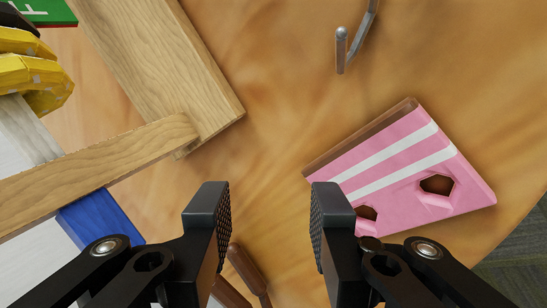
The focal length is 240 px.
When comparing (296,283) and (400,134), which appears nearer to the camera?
(400,134)

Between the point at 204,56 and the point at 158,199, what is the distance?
8.27 inches

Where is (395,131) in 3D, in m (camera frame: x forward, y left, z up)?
(0.110, -0.057, 0.011)

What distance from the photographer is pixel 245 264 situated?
0.232 metres

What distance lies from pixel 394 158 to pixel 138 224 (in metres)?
0.384

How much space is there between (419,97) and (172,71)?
15.1 cm

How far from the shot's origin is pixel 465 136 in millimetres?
105

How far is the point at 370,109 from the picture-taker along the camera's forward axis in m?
0.121

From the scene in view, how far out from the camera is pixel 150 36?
0.523 feet

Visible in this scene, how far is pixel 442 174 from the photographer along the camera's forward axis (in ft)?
0.358

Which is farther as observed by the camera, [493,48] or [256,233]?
[256,233]

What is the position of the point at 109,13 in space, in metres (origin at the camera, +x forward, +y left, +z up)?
(0.170, 0.118, 0.101)

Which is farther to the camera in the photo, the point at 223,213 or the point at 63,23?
the point at 63,23

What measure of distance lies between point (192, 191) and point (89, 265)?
21.2 cm

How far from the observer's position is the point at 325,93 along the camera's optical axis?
12.9 centimetres

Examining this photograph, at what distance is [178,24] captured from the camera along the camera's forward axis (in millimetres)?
144

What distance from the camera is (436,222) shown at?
12.9 cm
